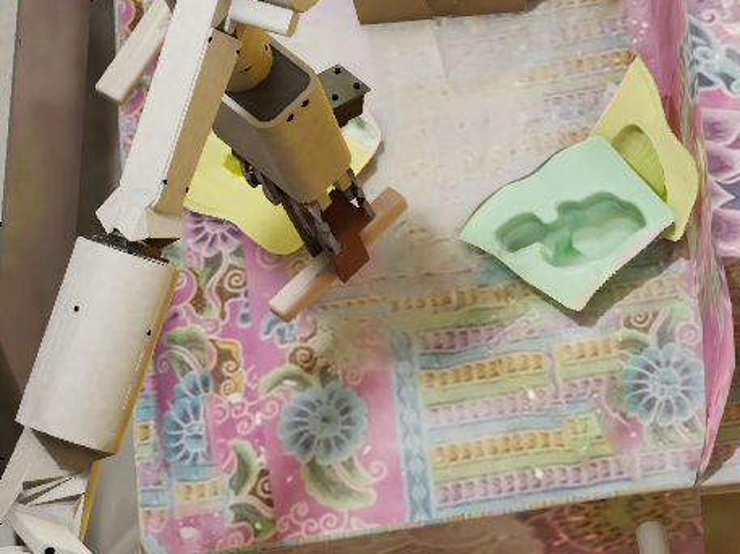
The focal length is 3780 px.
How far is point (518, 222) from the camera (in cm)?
223.2
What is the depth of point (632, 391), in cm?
218.2
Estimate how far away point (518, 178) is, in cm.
224.2
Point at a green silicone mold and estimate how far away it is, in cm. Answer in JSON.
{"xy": [527, 227], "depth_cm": 223.6}
